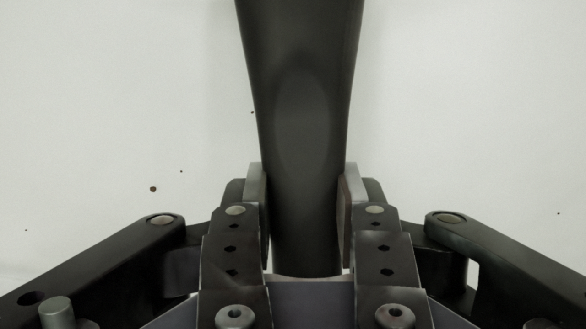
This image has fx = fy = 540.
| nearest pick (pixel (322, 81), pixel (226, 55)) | pixel (322, 81) |
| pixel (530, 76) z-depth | 23.4 centimeters |
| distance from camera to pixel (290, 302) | 10.5 centimeters |
